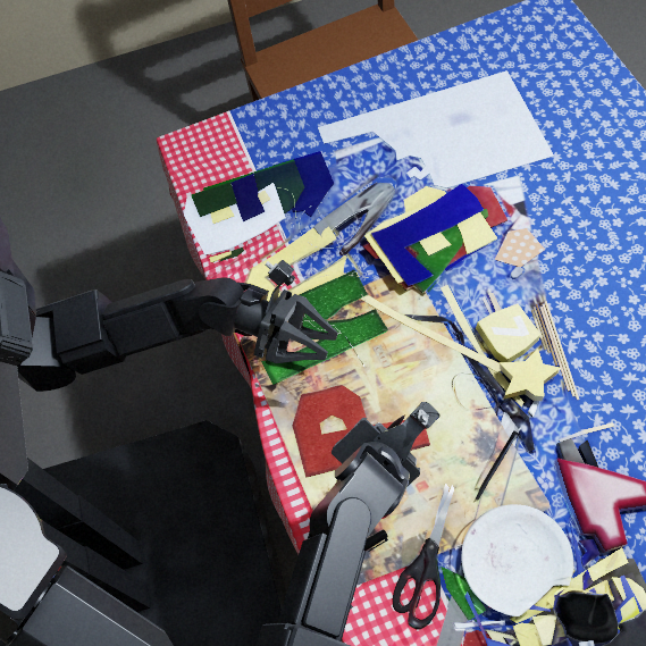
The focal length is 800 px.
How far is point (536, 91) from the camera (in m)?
1.495
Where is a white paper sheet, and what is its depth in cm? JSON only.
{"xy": [483, 147], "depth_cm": 145.2}
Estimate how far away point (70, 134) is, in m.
2.620
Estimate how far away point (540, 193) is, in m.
1.394
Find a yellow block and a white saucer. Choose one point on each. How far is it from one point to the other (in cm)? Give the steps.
Yellow block: pixel (510, 325), depth: about 126.4 cm
White saucer: pixel (496, 547), depth: about 113.2 cm
Gap across the image: about 32.4 cm
Depth gap = 126.4 - 113.2 = 13.2 cm
Total distance = sqrt(gap across the image^2 + depth gap^2) = sqrt(32.4^2 + 13.2^2) = 35.0 cm
